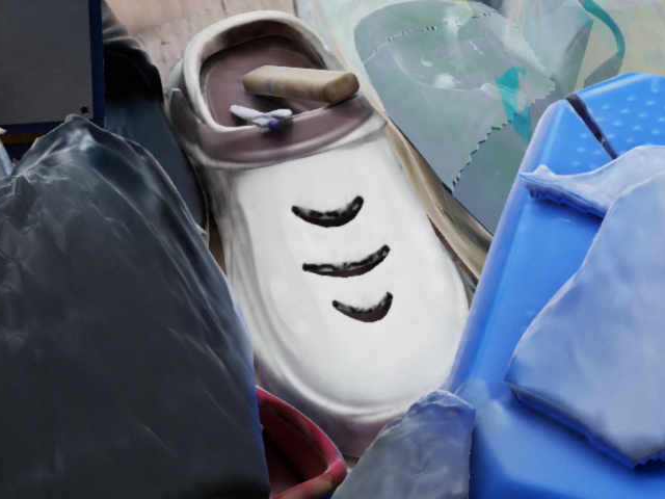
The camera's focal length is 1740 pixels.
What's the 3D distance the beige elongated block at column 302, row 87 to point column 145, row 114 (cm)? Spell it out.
Thirteen centimetres
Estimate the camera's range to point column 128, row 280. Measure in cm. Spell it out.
Fifty-two centimetres
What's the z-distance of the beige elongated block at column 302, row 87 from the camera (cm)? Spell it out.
Ninety-three centimetres
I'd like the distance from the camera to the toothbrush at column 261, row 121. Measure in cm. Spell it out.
Ninety centimetres
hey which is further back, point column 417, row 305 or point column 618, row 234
Point column 417, row 305
